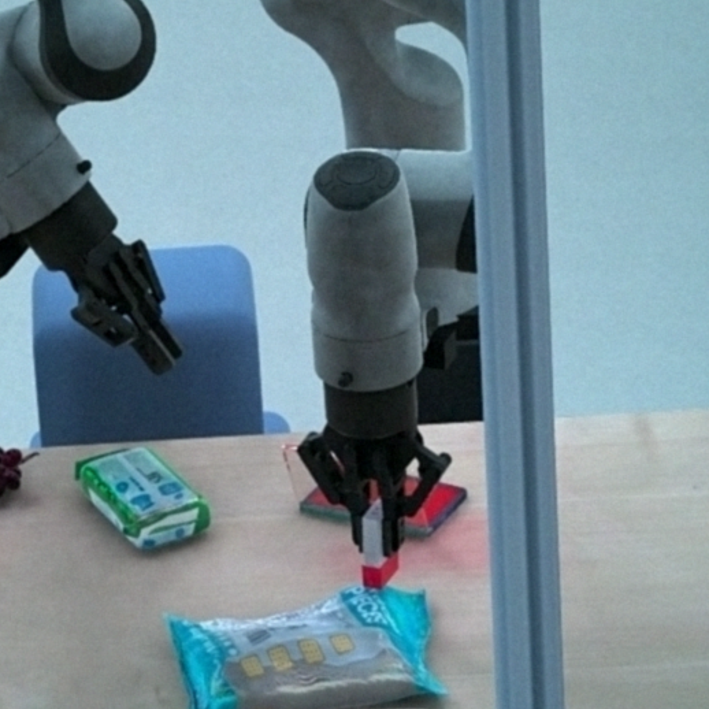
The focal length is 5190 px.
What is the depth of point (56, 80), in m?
4.353
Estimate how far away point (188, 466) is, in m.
4.584
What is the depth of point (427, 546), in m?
4.436
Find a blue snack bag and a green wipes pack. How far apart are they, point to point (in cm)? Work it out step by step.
Blue snack bag: pixel (320, 664), depth ~ 421.5 cm
Green wipes pack: pixel (144, 493), depth ~ 446.8 cm
Gap in the image plane ~ 20.1 cm
Depth gap = 446.8 - 421.5 = 25.3 cm
Distance = sqrt(gap in the image plane**2 + depth gap**2) = sqrt(20.1**2 + 25.3**2) = 32.3 cm
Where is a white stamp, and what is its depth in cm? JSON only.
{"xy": [372, 563], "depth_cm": 427.0}
